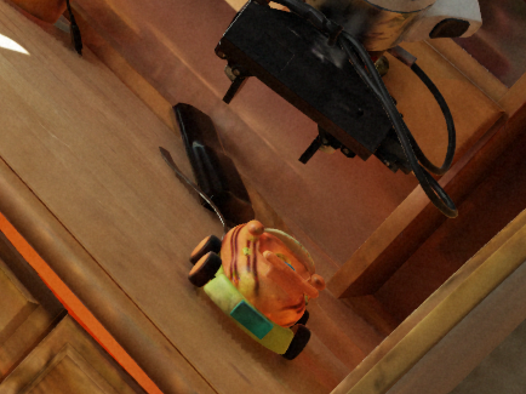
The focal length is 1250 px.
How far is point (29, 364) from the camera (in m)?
0.82
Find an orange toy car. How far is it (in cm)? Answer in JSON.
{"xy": [276, 291], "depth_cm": 87.0}
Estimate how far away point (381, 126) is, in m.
0.86
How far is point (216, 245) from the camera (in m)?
0.94
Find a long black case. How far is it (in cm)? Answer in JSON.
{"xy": [232, 194], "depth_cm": 112.0}
